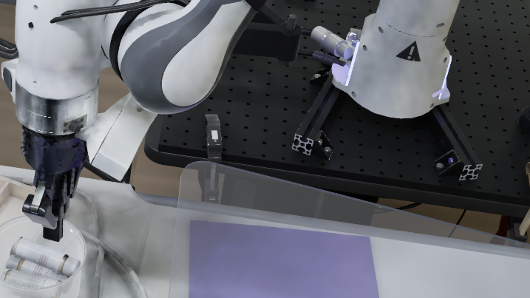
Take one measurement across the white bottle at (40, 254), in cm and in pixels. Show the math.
True span ≈ 6.3 cm
Opposite edges: (14, 244), (64, 264)
Span in the image = √((64 − 14)² + (264 − 244)²) = 54 px
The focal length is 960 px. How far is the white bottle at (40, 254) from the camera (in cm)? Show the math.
Depth = focal length × true span / span in the image = 960 × 6.3 / 54 = 112.0 cm
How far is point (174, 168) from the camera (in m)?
2.531
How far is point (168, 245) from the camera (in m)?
1.337
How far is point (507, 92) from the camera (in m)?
1.630
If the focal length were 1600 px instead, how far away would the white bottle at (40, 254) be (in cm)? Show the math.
Depth = focal length × true span / span in the image = 1600 × 6.3 / 54 = 186.7 cm
